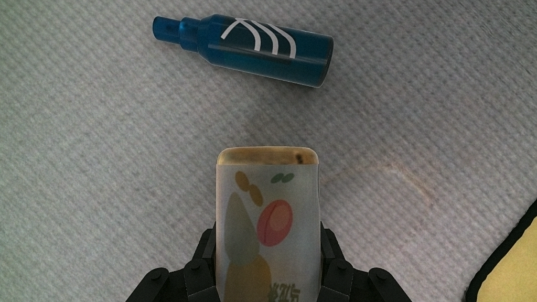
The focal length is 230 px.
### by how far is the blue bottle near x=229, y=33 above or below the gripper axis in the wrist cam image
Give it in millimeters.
up: 138 mm

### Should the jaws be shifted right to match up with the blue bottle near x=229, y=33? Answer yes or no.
no

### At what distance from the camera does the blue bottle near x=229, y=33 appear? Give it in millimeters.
about 178 mm

